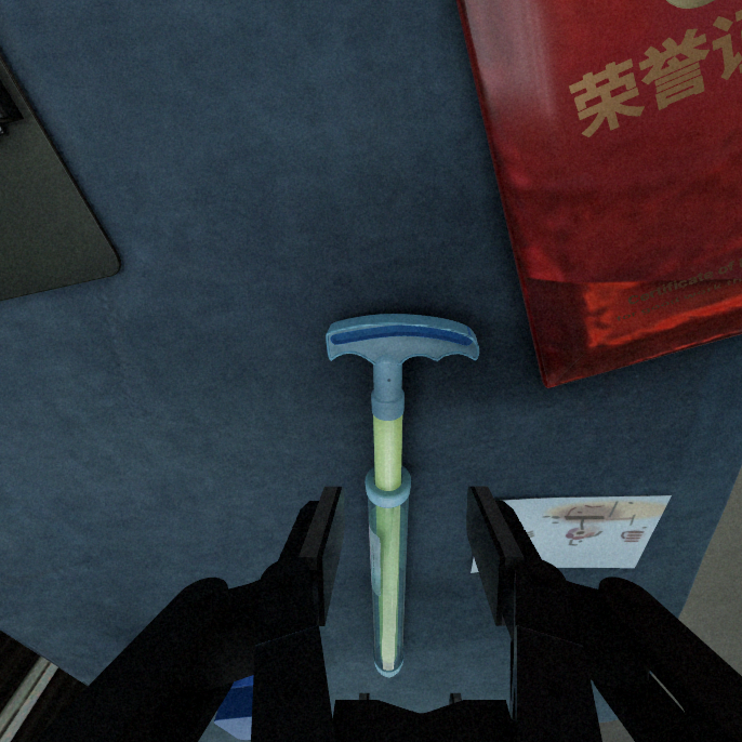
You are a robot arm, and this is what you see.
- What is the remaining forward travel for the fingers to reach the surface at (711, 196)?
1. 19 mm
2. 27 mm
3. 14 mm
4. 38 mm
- 4
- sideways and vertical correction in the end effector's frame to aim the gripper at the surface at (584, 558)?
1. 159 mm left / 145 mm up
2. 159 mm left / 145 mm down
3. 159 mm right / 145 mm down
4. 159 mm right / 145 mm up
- 3
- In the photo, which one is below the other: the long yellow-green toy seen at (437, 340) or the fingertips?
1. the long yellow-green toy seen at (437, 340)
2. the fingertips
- 2
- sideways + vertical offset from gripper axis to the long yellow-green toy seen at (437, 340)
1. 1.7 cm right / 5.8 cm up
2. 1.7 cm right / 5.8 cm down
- 1
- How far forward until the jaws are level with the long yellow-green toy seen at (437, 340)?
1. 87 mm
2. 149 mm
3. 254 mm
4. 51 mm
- 4
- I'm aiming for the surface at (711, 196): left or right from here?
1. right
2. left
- 1
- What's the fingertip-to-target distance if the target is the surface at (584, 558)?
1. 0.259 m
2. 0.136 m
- 1
